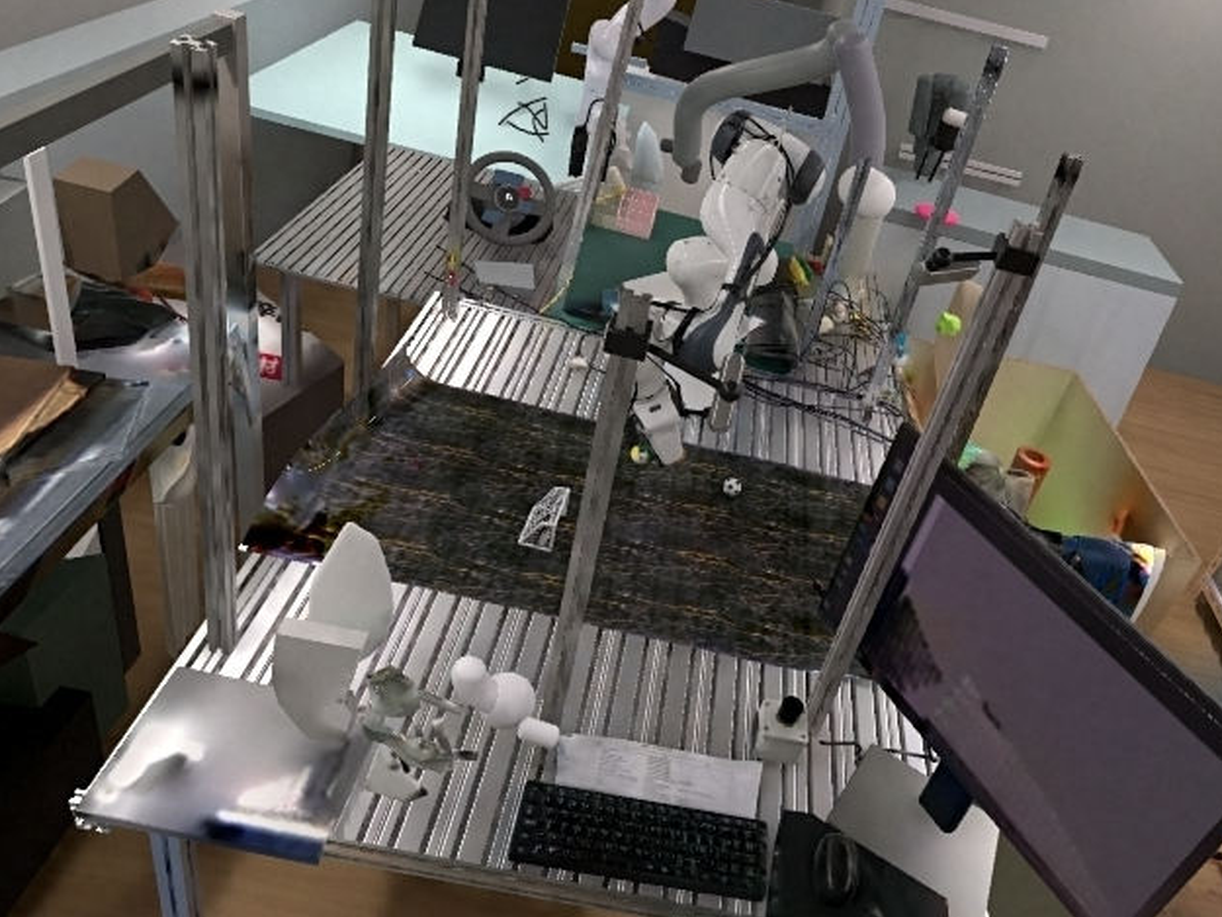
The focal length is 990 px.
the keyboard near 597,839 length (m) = 0.3
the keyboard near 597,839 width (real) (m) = 0.1
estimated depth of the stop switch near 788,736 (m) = 1.5
